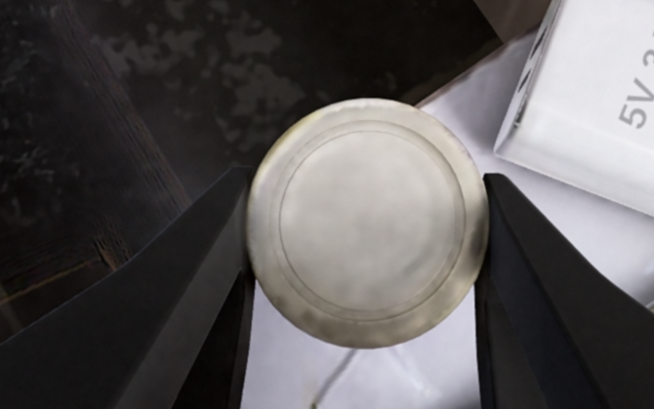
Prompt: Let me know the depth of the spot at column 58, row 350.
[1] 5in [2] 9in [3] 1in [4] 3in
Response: [4]

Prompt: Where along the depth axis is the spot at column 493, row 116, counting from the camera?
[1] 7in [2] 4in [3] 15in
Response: [1]

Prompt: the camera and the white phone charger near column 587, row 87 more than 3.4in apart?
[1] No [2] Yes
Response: [2]

